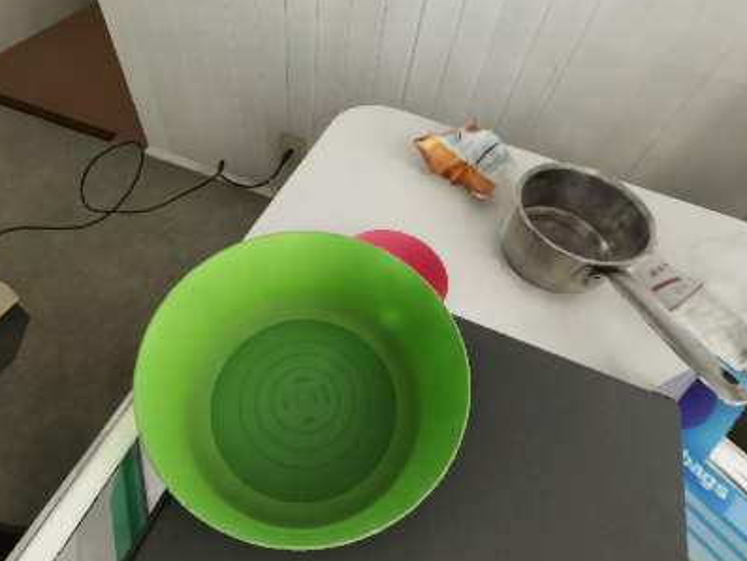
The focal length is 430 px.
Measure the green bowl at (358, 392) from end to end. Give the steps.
Physical size ≈ 12.0 cm
Opposite edges: (133, 390), (470, 390)
Size in the image = 470 − 133 = 337 px
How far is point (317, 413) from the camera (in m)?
0.190
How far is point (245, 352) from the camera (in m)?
0.204
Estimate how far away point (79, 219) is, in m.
1.440
